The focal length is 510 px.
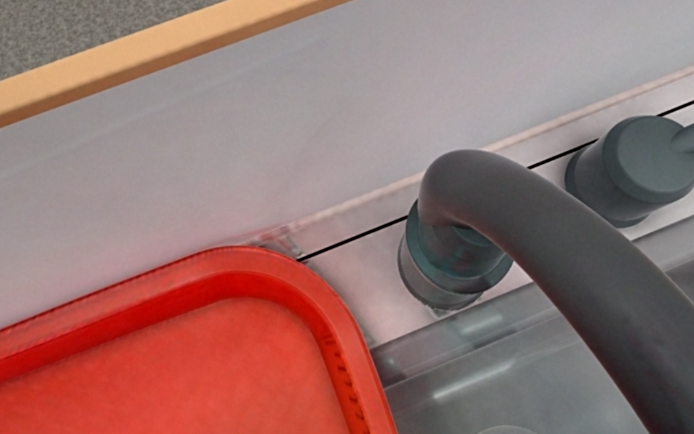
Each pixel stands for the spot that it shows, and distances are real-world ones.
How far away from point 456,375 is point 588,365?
7.2 centimetres

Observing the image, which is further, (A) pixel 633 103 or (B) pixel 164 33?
(A) pixel 633 103

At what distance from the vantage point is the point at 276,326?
222 millimetres

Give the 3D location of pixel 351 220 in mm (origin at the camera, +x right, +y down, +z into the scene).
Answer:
(2, 1, 240)

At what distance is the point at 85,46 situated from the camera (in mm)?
1107

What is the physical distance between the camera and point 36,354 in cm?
21.3

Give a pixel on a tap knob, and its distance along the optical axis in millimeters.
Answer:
[628,193], 203 millimeters

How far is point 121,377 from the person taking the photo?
8.59 inches

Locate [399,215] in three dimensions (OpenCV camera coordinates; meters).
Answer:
(0.024, -0.001, 0.240)

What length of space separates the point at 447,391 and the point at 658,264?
121 mm

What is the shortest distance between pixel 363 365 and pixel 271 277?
51mm

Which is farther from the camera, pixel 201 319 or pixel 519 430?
pixel 519 430

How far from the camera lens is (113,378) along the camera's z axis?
218mm

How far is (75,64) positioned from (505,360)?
0.256 m

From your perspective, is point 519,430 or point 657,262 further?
point 519,430

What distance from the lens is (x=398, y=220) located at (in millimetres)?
239

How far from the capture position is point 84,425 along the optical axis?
0.702 ft

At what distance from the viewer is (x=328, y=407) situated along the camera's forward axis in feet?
0.703
